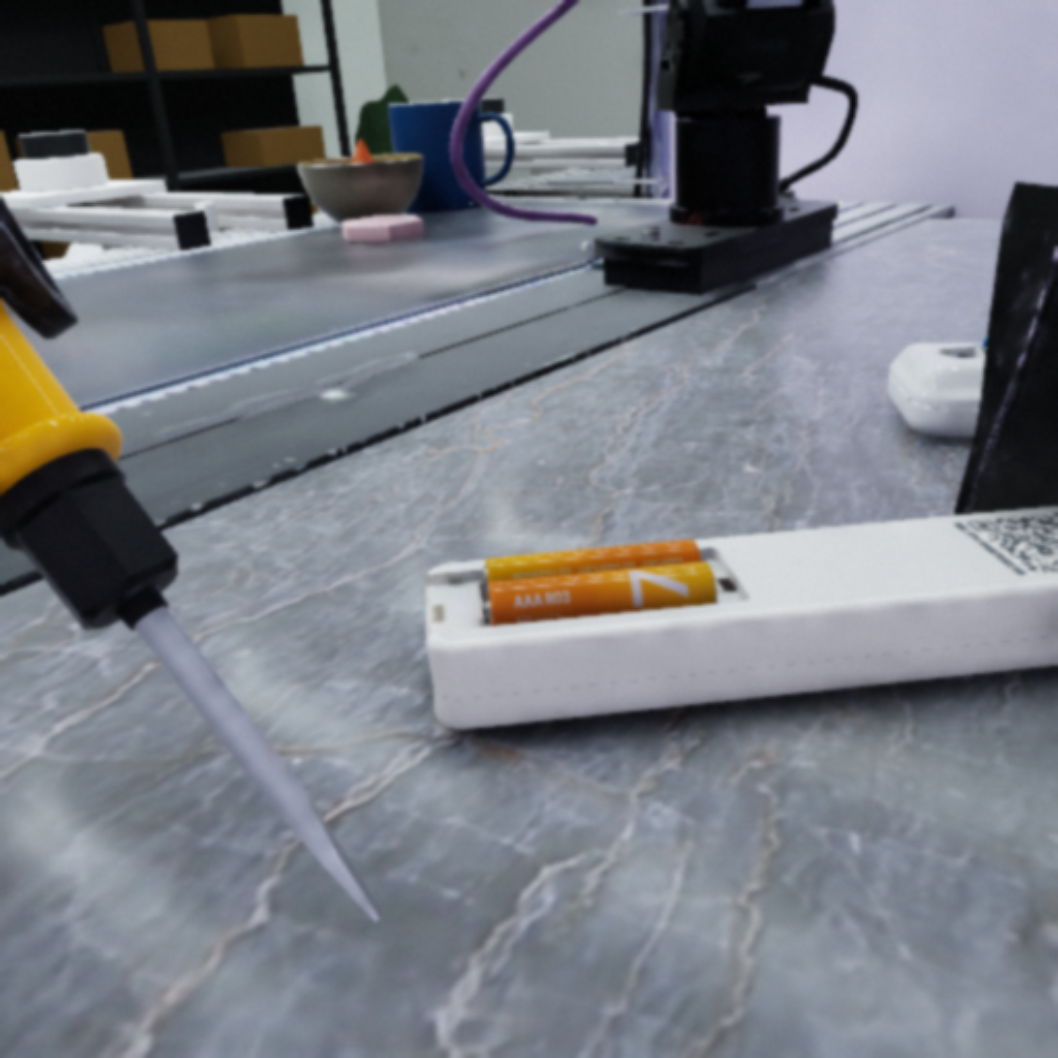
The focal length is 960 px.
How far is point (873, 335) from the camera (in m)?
0.432
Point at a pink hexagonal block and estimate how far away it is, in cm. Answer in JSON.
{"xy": [389, 230], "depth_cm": 76.8}
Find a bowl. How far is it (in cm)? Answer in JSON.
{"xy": [331, 187], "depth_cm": 84.1}
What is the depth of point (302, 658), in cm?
21.2
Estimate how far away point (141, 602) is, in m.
0.105
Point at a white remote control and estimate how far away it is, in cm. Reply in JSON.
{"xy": [782, 612], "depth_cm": 17.8}
